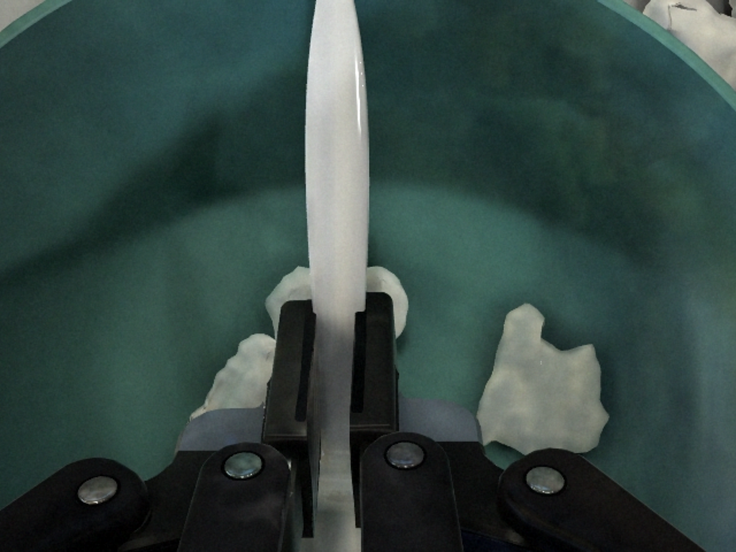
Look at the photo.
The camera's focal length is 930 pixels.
What distance is the foam chip at pixel (541, 389) from the camera at? Round it. Spell it out.
Eight inches.

Assess if pixel (351, 136) is at a larger distance from the camera than pixel (533, 177). Answer yes or no.
No.

camera to pixel (584, 308) distance pls
Round it. Spell it out.
Eight inches.

I'm checking: pixel (268, 419) further than 3 inches from the camera? Answer yes or no.
Yes.

Along the viewing direction, how far away is pixel (311, 61)? Round it. Spell it out.
Six inches.

What is the depth value of pixel (667, 464)? Round it. Spell it out.
Eight inches.

